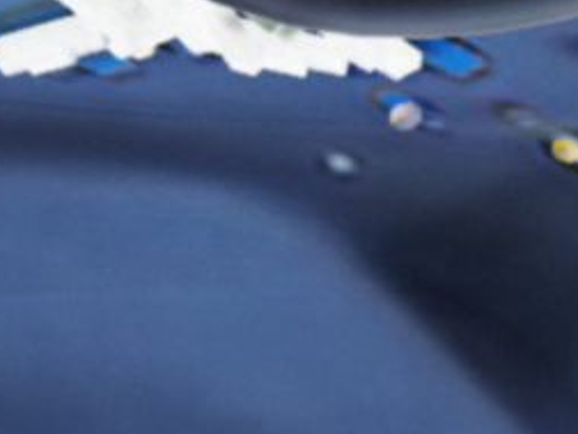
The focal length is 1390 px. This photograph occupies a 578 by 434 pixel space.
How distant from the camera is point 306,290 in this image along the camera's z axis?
1.189ft

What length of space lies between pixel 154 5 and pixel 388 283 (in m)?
0.108

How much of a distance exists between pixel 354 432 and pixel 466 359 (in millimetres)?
35

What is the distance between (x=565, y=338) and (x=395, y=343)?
1.83 inches

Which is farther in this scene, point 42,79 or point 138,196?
point 138,196

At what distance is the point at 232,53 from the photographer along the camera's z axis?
29.7 centimetres

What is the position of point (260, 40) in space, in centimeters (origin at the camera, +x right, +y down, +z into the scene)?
(-0.6, -3.9, 30.8)

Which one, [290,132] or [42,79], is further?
[290,132]

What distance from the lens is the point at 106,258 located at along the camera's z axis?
36.3 centimetres

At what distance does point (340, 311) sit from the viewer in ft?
1.187

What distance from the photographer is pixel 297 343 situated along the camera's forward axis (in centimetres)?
36.4

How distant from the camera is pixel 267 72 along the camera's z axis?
1.110ft

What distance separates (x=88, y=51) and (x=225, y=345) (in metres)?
0.091

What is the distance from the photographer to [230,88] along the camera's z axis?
13.60 inches

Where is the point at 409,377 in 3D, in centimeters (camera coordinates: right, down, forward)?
(3.1, 4.2, 36.0)

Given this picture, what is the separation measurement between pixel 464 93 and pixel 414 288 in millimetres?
54

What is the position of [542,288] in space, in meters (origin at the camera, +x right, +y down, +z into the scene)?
(0.069, 0.019, 0.378)

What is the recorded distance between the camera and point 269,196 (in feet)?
1.224

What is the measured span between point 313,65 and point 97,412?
11.4 cm

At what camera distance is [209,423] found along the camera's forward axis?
14.33 inches
